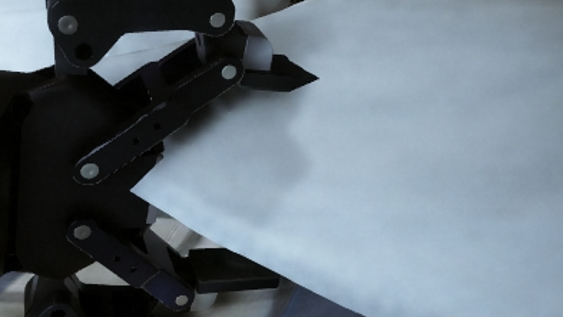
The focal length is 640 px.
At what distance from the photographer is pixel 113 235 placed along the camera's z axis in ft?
0.759

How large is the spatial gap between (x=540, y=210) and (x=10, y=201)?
0.166 meters

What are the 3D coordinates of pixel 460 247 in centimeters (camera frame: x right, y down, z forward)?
(5.1, 2.5, 18.9)

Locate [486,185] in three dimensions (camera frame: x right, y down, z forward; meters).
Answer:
(0.061, 0.008, 0.194)

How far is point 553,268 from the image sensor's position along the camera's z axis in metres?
0.180

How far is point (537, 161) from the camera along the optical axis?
193 mm

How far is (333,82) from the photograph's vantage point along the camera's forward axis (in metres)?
0.232

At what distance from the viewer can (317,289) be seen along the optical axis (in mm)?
200

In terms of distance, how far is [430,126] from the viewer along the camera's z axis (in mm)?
209

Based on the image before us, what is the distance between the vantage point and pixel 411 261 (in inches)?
7.56

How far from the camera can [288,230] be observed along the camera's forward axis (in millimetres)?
206

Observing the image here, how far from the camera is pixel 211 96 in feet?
0.721

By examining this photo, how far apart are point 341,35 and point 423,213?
0.089 meters

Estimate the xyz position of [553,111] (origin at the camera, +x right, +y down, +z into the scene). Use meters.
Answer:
(0.083, -0.015, 0.200)
